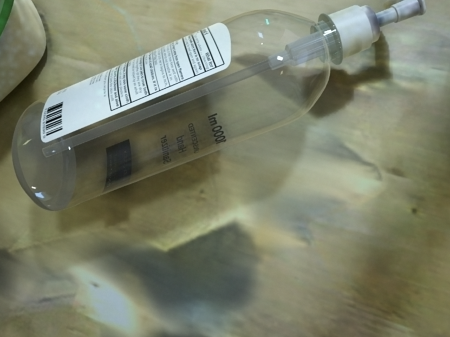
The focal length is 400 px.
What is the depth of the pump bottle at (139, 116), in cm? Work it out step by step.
Physical size ~ 21.2 cm
Edge pixels: (13, 165), (340, 39)
Size in pixels = sqrt((340 - 13)**2 + (165 - 39)**2) = 350 px
Depth = focal length * physical size / size in pixels = 400 * 21.2 / 350 = 24.2 cm
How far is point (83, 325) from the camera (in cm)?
29.2
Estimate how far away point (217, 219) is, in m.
0.29
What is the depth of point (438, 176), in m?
0.27
